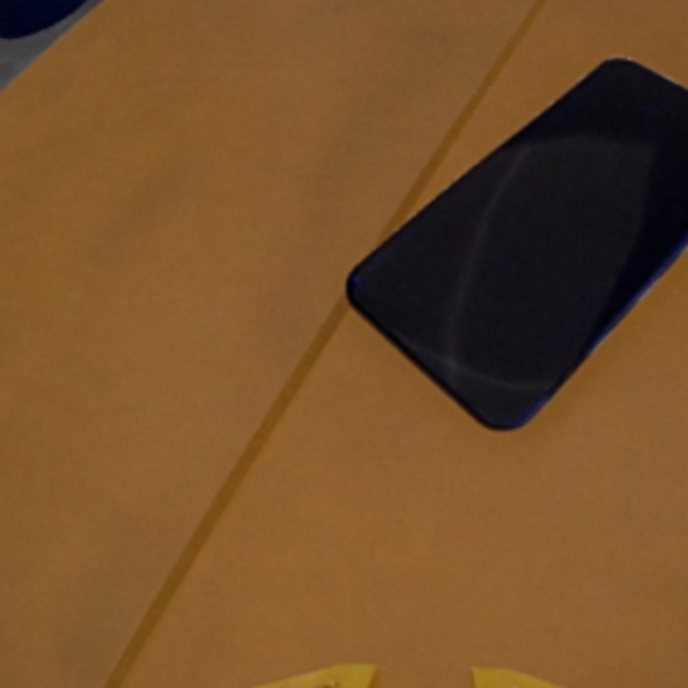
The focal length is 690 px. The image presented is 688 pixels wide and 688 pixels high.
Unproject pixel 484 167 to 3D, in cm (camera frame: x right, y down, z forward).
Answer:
(5.1, -6.5, 24.3)

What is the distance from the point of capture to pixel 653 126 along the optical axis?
239 mm

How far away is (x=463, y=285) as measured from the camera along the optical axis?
21.9 centimetres

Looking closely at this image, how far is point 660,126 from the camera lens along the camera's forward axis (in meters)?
0.238

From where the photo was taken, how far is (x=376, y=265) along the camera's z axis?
229mm

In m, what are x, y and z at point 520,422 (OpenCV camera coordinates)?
(0.051, 0.023, 0.192)

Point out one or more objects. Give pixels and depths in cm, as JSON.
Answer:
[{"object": "black smartphone", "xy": [556, 268], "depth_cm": 21.5}]

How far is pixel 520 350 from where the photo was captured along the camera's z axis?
0.667 feet

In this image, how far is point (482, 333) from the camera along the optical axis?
0.209 metres

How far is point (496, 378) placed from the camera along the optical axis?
20.0 cm

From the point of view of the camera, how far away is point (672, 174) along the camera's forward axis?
0.740 feet
